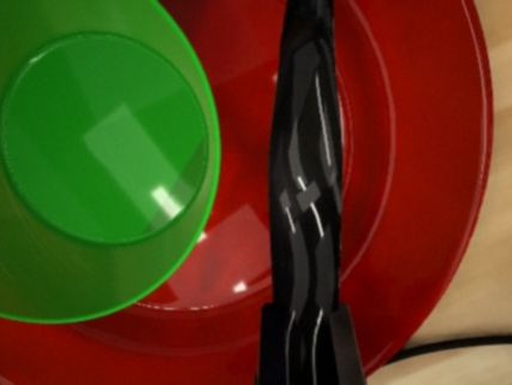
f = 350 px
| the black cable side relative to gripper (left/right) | right |
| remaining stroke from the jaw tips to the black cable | 3.3 centimetres |
